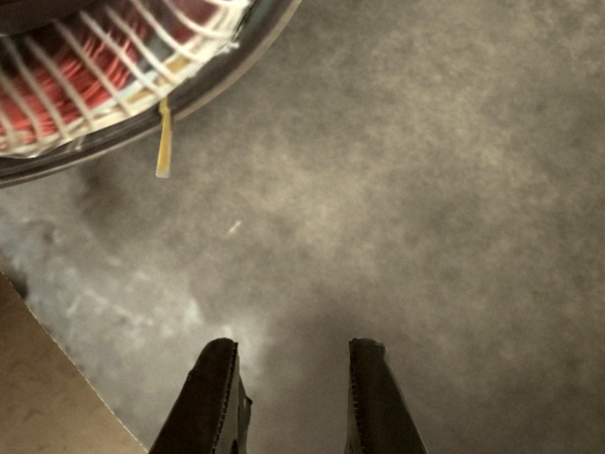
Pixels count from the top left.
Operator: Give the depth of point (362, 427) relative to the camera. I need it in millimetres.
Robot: Approx. 88 millimetres.
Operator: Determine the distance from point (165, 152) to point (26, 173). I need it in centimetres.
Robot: Approx. 6.0 centimetres.
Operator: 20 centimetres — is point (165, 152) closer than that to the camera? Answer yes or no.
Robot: No.
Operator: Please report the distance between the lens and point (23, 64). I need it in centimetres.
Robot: Approx. 28.0 centimetres.
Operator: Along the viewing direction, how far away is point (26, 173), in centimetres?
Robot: Approx. 30.8 centimetres.
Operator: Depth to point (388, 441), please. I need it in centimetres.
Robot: Approx. 8.5 centimetres.
